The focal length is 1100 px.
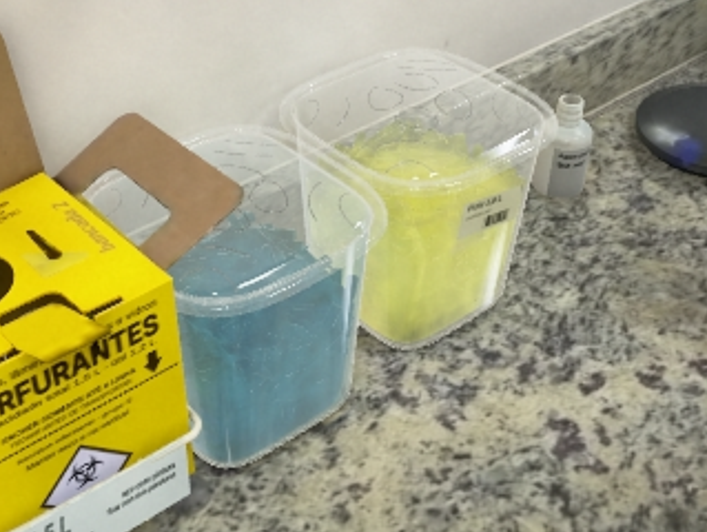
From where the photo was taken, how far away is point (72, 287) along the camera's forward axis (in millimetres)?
480

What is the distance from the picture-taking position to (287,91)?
68.9 cm

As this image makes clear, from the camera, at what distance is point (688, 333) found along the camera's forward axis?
2.333 ft

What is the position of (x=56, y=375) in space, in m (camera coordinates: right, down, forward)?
(-0.127, 0.047, 0.467)

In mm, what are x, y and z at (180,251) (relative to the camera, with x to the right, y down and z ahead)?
(-78, -6, 495)

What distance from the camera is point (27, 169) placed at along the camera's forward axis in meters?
0.544

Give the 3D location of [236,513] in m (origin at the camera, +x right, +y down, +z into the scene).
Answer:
(-0.063, 0.132, 0.587)

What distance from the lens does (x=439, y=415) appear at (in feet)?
2.126

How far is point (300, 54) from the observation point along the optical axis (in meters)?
0.681

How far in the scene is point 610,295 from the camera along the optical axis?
73.9 cm

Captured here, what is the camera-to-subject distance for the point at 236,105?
0.665m

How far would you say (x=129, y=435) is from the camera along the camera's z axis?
0.520 meters
